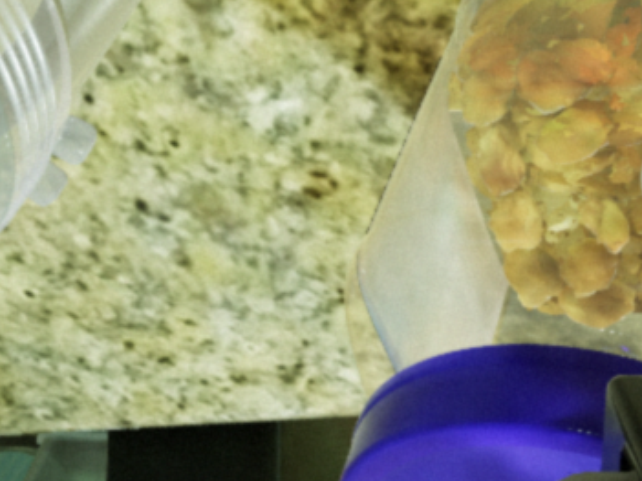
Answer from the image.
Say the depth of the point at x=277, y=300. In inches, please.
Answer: 20.3 inches
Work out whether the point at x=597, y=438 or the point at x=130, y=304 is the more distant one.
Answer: The point at x=130, y=304
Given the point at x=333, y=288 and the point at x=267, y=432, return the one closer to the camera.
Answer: The point at x=333, y=288
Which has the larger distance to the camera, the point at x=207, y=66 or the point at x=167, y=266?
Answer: The point at x=167, y=266
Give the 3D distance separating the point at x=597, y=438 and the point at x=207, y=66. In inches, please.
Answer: 9.8 inches
